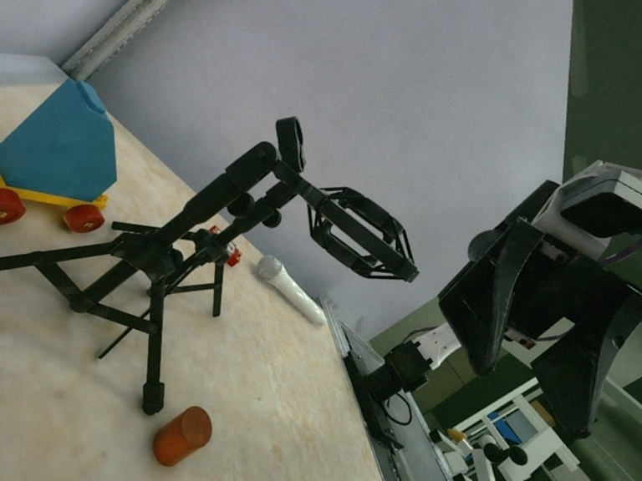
* **the wooden cylinder at pixel column 193, row 425 z-depth:** 214 mm
* **the white microphone at pixel column 268, row 268 range from camera:** 558 mm
* **the black microphone tripod at pixel column 227, row 185 z-depth:** 194 mm
* **pixel column 54, row 27 z-depth:** 379 mm
* **distance camera to pixel column 546, row 271:** 254 mm
* **proximity winner pixel column 119, row 157 vs pixel column 331, row 251:** pixel column 331, row 251
